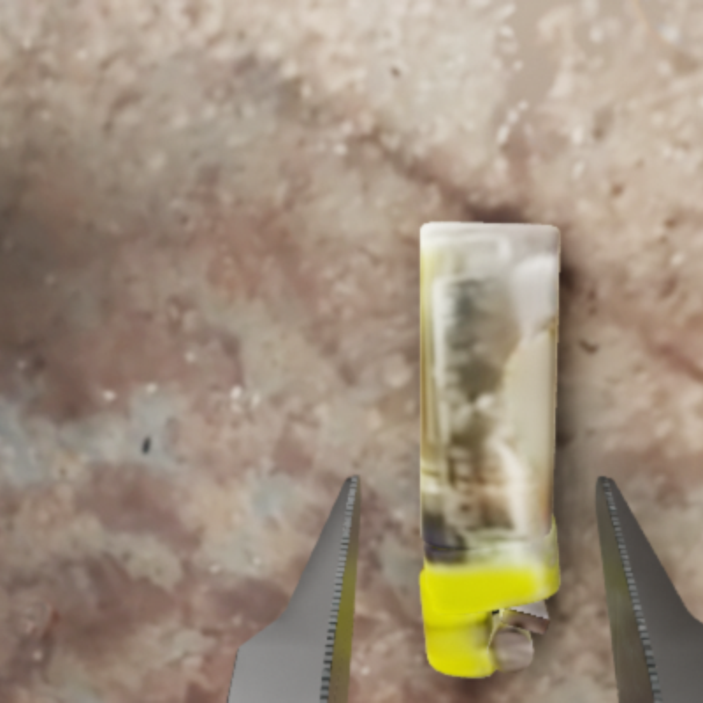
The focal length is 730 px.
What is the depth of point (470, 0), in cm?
13.0
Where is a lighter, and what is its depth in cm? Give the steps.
Location: (485, 336)
Opposite edges: (490, 223), (490, 676)
Apparent size = 676 - 223 = 453 px
True size ≈ 8.2 cm
Distance = focal length · true size / apparent size = 730 · 8.2 / 453 = 13.2 cm
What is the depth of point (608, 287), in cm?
13.6
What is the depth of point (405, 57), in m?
0.13
